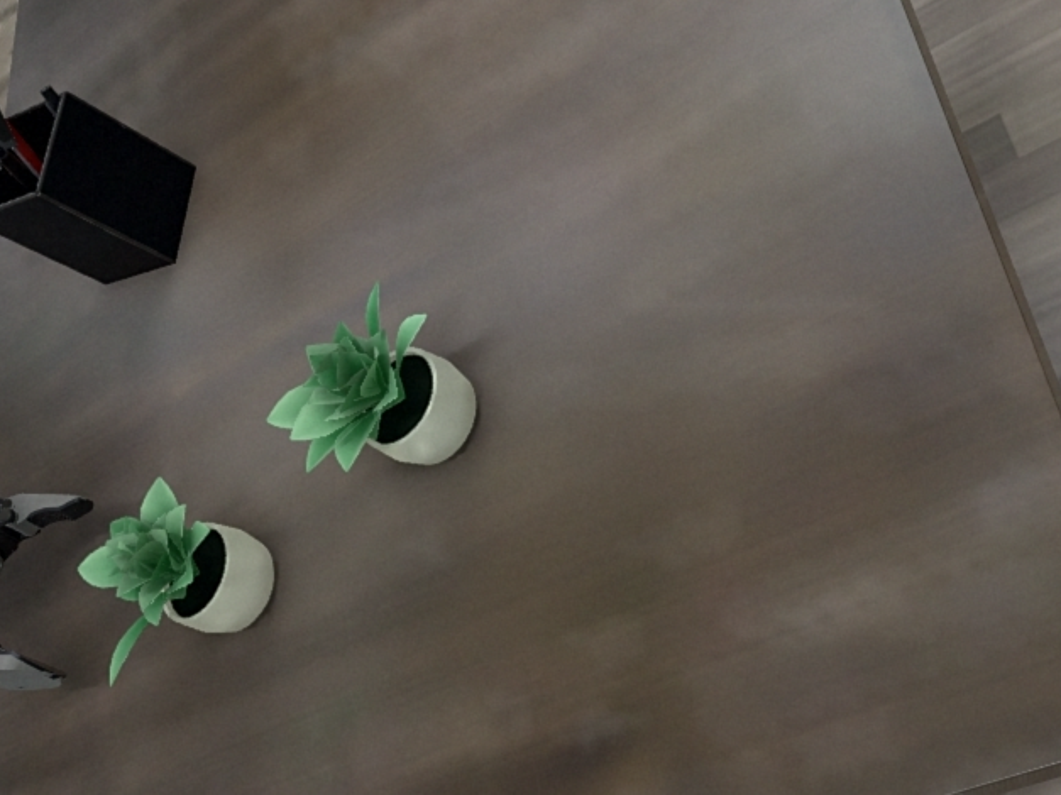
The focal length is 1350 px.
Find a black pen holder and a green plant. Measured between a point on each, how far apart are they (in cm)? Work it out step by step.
Black pen holder: pixel (105, 197), depth ~ 97.4 cm
Green plant: pixel (241, 575), depth ~ 78.8 cm
Offset in the image plane ~ 27.7 cm
Depth offset = 97.4 - 78.8 = 18.6 cm
Distance = sqrt(offset in the image plane**2 + depth offset**2) = sqrt(27.7**2 + 18.6**2) = 33.4 cm
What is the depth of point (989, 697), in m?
0.54
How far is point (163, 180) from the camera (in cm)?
102.1
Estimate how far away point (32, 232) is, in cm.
98.6
